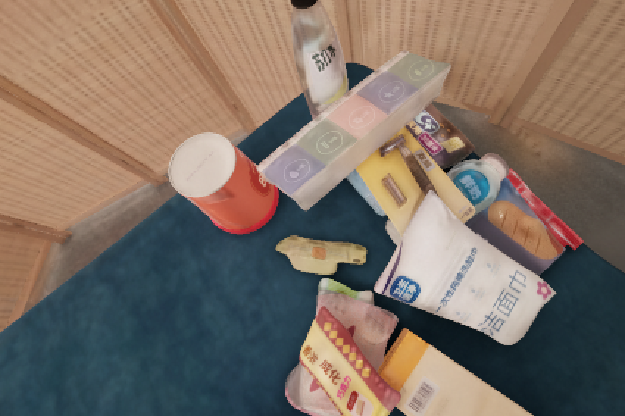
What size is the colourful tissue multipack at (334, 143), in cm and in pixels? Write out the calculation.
Real size ≈ 24.9 cm
Edge pixels: (280, 189), (435, 60)
Size in the image = √((435 - 280)² + (189 - 60)²) = 202 px
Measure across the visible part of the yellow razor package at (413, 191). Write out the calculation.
Real size ≈ 9.1 cm
Edge pixels: (386, 215), (440, 168)
Size in the image = √((440 - 386)² + (215 - 168)²) = 72 px
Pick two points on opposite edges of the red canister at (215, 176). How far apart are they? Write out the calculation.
Real size ≈ 14.0 cm
Edge pixels: (179, 146), (264, 216)
Size in the image = √((264 - 179)² + (216 - 146)²) = 110 px
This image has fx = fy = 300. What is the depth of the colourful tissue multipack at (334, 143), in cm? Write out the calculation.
Depth = focal length · real size / size in the image = 300 · 24.9 / 202 = 37.0 cm
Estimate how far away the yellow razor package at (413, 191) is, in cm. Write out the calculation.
Depth = focal length · real size / size in the image = 300 · 9.1 / 72 = 37.9 cm
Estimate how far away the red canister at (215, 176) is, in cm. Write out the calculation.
Depth = focal length · real size / size in the image = 300 · 14.0 / 110 = 38.2 cm
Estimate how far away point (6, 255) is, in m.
1.185
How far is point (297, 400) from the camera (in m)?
0.351
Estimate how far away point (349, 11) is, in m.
1.062
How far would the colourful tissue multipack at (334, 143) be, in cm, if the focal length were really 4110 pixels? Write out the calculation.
Depth = focal length · real size / size in the image = 4110 · 24.9 / 202 = 506.6 cm
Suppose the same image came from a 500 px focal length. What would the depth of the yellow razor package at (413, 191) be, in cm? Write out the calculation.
Depth = focal length · real size / size in the image = 500 · 9.1 / 72 = 63.2 cm
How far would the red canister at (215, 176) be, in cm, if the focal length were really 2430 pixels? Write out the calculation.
Depth = focal length · real size / size in the image = 2430 · 14.0 / 110 = 309.3 cm
